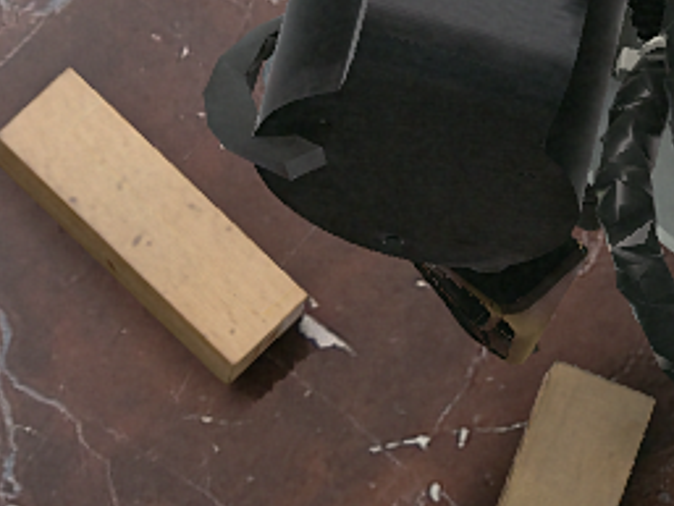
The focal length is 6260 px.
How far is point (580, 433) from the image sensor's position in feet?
4.553

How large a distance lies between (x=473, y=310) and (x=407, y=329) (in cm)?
8.3

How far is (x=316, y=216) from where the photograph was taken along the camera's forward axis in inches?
45.71

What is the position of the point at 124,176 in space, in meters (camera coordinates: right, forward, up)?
(-0.047, 1.392, 0.017)

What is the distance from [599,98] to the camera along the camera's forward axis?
3.764ft

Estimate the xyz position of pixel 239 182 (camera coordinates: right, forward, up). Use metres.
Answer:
(-0.022, 1.411, 0.016)

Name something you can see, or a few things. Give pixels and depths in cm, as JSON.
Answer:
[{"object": "plain wood block", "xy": [140, 224], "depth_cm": 138.9}]

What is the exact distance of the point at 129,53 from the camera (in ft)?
4.649

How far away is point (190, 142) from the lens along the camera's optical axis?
141.2 centimetres

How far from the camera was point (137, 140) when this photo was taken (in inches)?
54.92

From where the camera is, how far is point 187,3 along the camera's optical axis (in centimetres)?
142.3

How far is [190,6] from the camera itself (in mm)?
1423
